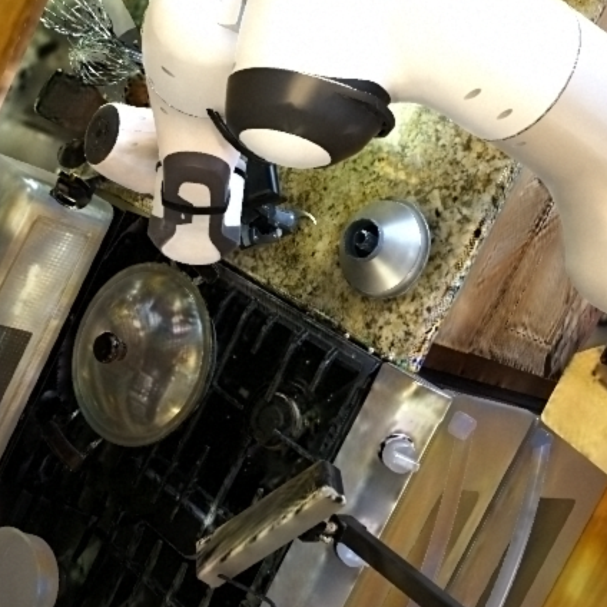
Straight-line distance, point (x=551, y=424) to the stove seen at (x=232, y=281): 0.51 meters.
In this image, the depth of point (x=149, y=128) is roughly 1.06 meters.
Of the two, the stove seen at (x=232, y=281) and the yellow rectangular sheet seen at (x=594, y=407), the farther is the stove.
As the crow flies, the pan lid seen at (x=156, y=335) to point (x=315, y=113) is 0.79 meters.
From the lens, the grey lid seen at (x=385, y=264) is about 1.29 meters away.
